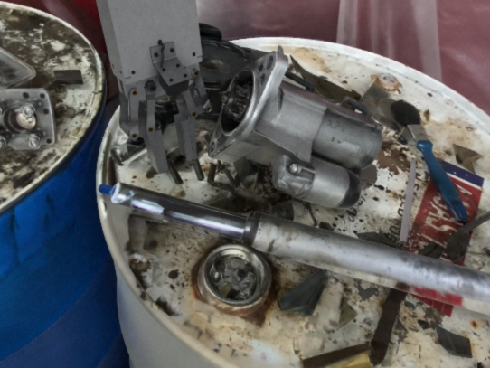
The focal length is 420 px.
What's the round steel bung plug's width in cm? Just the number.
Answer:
7.0
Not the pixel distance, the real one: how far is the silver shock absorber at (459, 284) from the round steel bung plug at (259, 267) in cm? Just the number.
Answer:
19.7
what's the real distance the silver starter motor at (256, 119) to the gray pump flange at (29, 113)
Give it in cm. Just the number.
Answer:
27.1
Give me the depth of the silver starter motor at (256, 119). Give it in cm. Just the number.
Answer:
43.9
